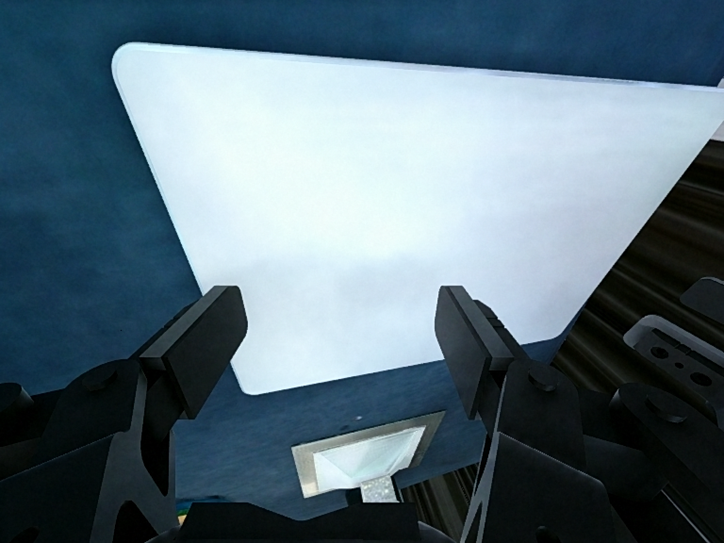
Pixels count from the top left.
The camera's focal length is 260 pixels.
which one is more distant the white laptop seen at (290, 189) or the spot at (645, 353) The spot at (645, 353)
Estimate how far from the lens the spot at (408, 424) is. 33.2 cm
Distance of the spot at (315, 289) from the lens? 15.1 cm
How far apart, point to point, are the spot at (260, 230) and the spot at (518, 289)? 18.4 cm
